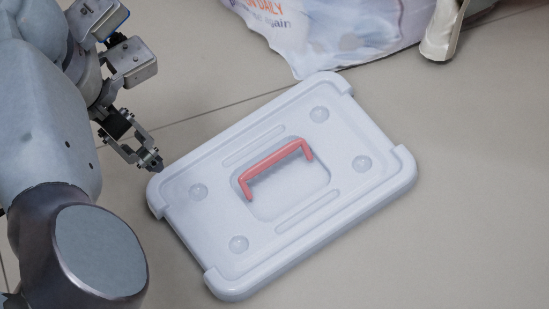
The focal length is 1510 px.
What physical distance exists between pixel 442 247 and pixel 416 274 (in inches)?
1.75

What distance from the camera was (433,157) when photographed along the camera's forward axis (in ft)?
5.843

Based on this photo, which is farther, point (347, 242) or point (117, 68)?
point (347, 242)

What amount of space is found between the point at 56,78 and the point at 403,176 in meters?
0.551

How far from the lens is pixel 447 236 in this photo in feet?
5.662

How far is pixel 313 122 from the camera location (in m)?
1.802

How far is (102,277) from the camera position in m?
1.115

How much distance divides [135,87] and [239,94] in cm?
13.2

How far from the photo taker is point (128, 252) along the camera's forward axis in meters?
1.151

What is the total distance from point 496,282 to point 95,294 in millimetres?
700

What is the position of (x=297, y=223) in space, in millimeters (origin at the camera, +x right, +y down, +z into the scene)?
(27, 79, 1734)

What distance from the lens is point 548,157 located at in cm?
176.4

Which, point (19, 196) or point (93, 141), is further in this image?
point (93, 141)

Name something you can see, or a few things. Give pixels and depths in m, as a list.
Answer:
- white plastic lid (296, 141): 1.757 m

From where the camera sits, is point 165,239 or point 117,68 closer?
point 117,68

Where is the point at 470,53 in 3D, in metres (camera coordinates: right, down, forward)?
(0.240, -0.124, 1.851)

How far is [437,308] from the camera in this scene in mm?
1681

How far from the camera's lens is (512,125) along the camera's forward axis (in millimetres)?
1792
